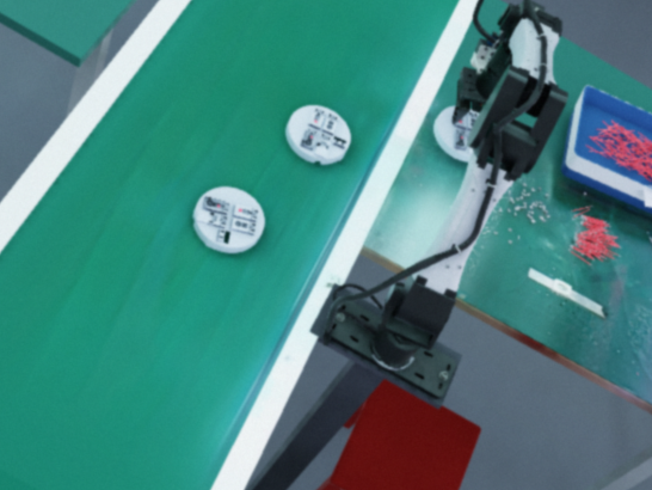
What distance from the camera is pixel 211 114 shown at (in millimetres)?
1803

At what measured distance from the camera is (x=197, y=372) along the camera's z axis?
5.198 feet

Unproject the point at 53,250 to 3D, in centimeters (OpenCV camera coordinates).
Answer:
(-37.8, 0.6, 160.8)

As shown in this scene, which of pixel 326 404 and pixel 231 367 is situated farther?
pixel 326 404

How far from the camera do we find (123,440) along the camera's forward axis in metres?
1.51

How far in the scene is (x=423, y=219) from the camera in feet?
5.98

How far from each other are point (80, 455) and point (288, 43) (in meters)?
0.79

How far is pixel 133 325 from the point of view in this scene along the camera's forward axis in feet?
5.21

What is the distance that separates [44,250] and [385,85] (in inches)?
25.99

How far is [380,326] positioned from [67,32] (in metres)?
0.68

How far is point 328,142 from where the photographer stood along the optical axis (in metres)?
1.82

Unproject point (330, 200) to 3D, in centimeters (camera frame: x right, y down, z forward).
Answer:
(0.7, -7.1, 179.1)

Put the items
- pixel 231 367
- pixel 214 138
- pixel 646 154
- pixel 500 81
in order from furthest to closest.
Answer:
1. pixel 646 154
2. pixel 214 138
3. pixel 231 367
4. pixel 500 81

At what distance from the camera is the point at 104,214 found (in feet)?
5.44

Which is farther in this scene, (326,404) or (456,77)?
(456,77)

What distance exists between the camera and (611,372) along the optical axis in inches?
70.42

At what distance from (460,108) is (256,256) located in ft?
1.36
